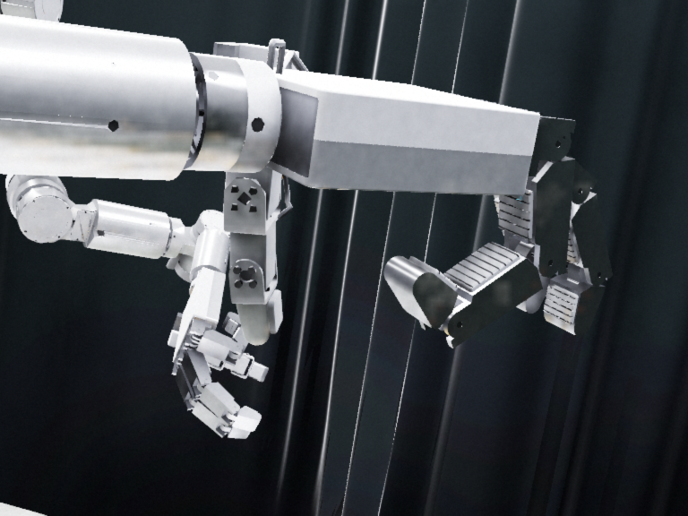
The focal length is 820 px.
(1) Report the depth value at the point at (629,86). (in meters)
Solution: 1.69m
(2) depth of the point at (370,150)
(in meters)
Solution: 0.29m
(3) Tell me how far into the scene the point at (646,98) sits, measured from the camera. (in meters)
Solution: 1.68m
